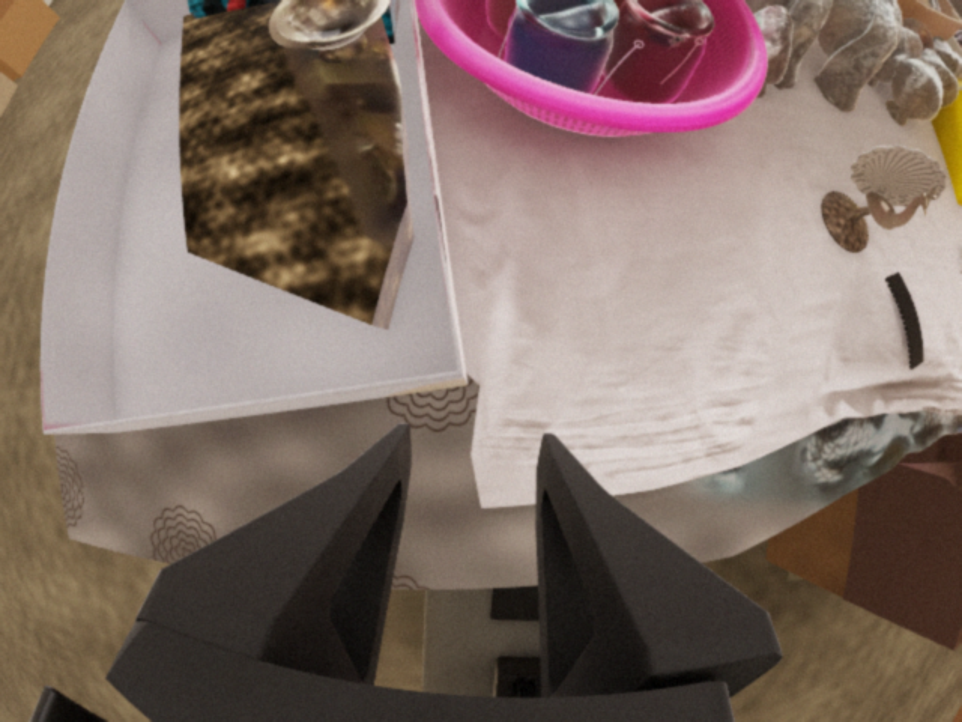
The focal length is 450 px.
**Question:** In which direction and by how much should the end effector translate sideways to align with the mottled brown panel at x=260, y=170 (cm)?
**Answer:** It comes to 15.6 cm to the left.

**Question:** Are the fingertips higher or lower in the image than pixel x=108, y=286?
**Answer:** The fingertips are lower in the image.

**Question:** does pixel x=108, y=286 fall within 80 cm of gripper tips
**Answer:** yes

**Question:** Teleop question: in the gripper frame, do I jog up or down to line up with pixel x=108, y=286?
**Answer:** In the gripper's own frame, pointing straight at pixel x=108, y=286 requires the gripper to move down.

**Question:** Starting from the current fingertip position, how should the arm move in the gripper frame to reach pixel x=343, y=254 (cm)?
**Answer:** It's 8.7 cm to the left, 0.2 cm up and 16.0 cm forward.

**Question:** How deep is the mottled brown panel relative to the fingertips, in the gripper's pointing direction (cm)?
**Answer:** Around 19.6 cm forward.

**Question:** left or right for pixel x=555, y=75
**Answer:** Right, judging by the image.

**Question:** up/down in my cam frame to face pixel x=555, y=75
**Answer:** Move up in the image.

